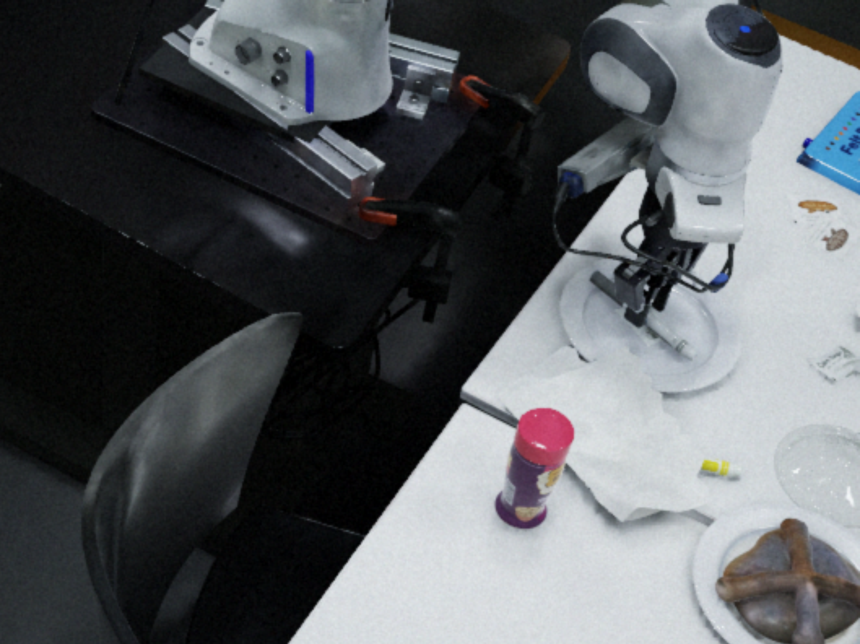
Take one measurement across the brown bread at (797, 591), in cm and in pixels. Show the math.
Actual size ≈ 10.5 cm
Opposite edges: (751, 548), (840, 632)
Size in pixels = √((840 - 751)² + (632 - 548)²) = 122 px
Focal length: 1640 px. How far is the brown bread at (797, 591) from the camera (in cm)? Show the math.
Depth = focal length × actual size / size in pixels = 1640 × 10.5 / 122 = 141.1 cm
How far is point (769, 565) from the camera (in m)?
1.459
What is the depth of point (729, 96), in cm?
141.0
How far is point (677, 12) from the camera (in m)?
1.442
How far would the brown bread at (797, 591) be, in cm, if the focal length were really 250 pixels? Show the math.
Depth = focal length × actual size / size in pixels = 250 × 10.5 / 122 = 21.5 cm
